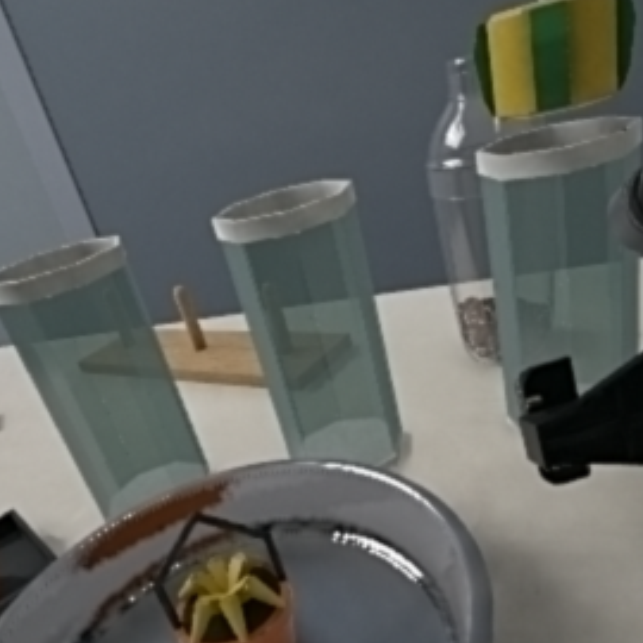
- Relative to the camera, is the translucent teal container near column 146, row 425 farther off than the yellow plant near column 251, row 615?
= yes
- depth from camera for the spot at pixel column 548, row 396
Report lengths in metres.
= 0.267
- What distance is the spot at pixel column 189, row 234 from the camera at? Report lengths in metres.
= 1.311
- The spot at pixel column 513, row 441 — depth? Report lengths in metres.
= 0.405
